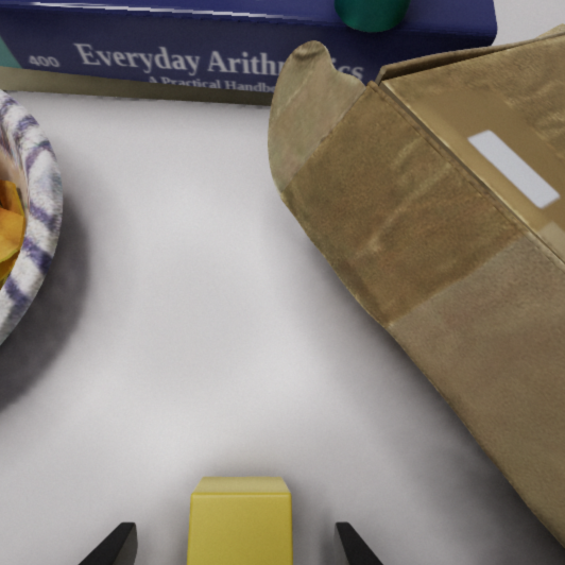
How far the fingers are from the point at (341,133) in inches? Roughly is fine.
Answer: ~5 in
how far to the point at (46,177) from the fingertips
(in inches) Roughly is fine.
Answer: ~5 in
